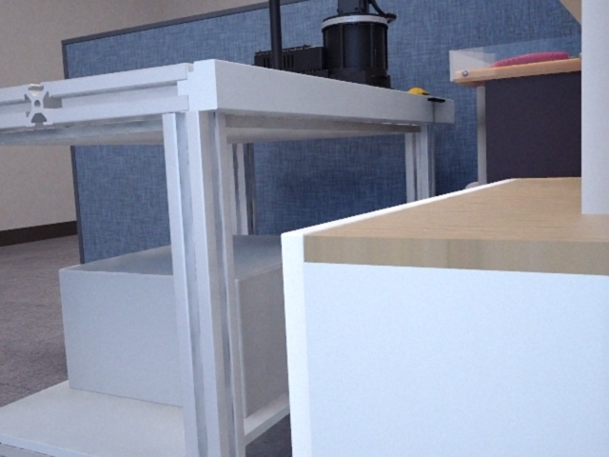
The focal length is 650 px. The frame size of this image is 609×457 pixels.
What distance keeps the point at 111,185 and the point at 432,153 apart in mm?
886

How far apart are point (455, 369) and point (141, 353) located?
582 millimetres

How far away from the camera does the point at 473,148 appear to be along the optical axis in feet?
3.904

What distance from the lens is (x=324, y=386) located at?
11.69 inches

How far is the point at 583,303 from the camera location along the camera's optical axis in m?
0.238

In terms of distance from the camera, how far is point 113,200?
165.3 centimetres

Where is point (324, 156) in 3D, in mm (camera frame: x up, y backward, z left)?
(147, -1343, -40)

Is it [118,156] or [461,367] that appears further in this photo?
[118,156]

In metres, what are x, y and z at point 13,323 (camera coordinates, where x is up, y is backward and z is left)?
(-0.297, -2.052, 0.912)

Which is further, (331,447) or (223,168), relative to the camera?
(223,168)

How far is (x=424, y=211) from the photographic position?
37.9 cm

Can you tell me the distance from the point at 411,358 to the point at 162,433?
0.492 m

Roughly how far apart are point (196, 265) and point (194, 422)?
0.470 feet

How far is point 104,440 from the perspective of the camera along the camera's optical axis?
2.249ft

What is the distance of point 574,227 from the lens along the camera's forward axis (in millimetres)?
278

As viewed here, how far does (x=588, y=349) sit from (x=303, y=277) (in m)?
0.122

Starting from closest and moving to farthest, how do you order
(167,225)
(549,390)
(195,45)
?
1. (549,390)
2. (195,45)
3. (167,225)

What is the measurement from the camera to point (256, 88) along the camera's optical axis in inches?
22.86

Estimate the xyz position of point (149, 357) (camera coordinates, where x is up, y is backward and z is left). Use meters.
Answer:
(-0.153, -0.774, 0.183)

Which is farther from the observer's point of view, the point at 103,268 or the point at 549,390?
the point at 103,268

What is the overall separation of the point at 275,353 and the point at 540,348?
55.0 cm

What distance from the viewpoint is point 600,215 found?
316mm

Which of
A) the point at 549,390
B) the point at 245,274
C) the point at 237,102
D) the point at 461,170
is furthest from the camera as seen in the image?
the point at 461,170
